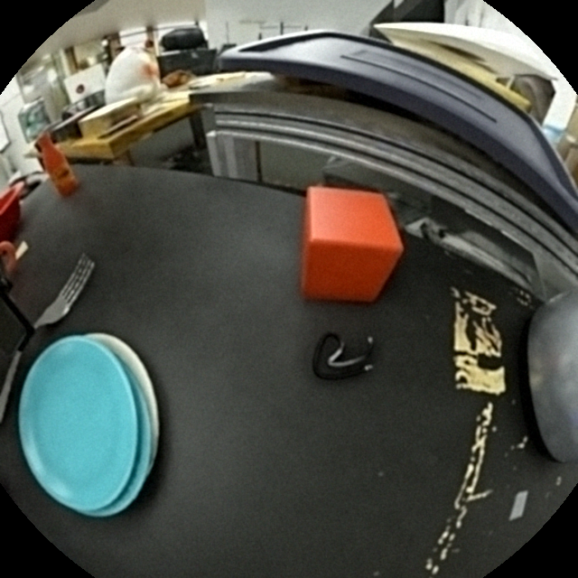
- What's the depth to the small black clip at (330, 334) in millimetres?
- approx. 124 mm
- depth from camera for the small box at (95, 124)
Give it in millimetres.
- approx. 284 mm
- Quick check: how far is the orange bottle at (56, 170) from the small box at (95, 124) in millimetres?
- approx. 200 mm
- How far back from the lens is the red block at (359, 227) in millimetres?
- approx. 105 mm
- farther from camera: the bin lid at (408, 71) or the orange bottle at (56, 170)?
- the orange bottle
